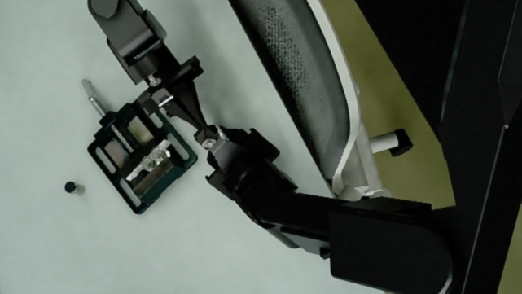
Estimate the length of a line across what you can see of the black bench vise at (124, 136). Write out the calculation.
Actual size ≈ 11.7 cm
Opposite edges: (95, 161), (148, 116)
Size in the image = √((148 - 95)² + (161 - 116)²) = 70 px
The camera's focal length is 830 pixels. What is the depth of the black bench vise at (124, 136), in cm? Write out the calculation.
Distance from the camera = focal length × actual size / size in the image = 830 × 11.7 / 70 = 138.7 cm
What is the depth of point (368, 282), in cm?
90.7
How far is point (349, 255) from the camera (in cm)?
92.7
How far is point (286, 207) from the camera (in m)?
1.049
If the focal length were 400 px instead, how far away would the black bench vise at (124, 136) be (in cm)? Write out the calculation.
Distance from the camera = focal length × actual size / size in the image = 400 × 11.7 / 70 = 66.9 cm
